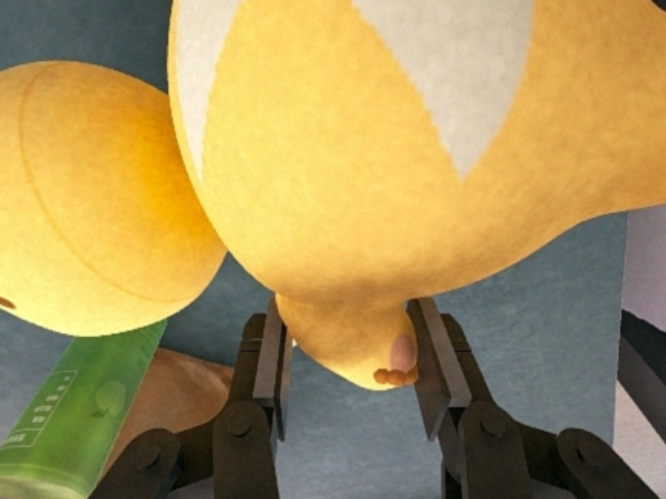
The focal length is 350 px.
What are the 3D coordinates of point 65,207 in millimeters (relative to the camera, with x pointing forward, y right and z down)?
(83, -67, -11)

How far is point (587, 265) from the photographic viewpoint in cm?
27.0

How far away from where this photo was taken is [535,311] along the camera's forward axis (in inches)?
11.83

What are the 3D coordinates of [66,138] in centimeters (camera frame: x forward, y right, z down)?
(8.4, -6.7, -2.8)

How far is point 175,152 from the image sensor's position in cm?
10.2

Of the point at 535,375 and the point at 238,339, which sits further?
the point at 535,375

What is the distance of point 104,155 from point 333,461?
499 mm

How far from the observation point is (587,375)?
36.0 centimetres

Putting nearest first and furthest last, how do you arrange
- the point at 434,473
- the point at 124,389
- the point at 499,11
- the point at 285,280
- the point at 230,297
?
the point at 499,11 < the point at 285,280 < the point at 124,389 < the point at 230,297 < the point at 434,473

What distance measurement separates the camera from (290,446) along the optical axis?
44.6 centimetres

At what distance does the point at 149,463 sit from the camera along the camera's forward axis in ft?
0.23

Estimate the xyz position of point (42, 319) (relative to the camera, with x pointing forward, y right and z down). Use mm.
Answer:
(100, -86, 21)

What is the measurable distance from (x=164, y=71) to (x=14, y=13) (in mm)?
71

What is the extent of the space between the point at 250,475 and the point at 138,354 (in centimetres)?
21.5

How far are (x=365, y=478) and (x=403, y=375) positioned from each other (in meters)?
0.50

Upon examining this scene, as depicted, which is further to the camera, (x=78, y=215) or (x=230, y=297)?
(x=230, y=297)

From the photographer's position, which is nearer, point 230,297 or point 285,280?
point 285,280

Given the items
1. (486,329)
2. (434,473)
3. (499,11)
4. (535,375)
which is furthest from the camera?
(434,473)

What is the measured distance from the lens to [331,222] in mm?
54

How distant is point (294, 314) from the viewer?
0.305 feet

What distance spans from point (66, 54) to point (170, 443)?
0.20 metres

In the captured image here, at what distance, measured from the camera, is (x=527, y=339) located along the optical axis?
323 mm

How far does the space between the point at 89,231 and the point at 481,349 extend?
1.082 feet
